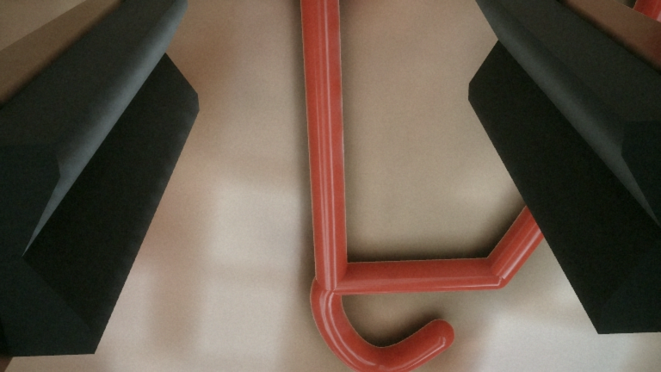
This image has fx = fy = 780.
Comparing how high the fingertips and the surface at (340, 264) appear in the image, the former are higher.
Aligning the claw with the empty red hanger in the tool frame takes 4.5 centimeters to the right and 5.7 centimeters down.
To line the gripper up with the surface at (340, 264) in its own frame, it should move 0.3 centimeters to the right and 6.2 centimeters down.
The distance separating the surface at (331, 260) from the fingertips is 6.9 centimeters.
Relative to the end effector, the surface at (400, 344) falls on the right.
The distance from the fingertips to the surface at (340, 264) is 7.1 centimeters.
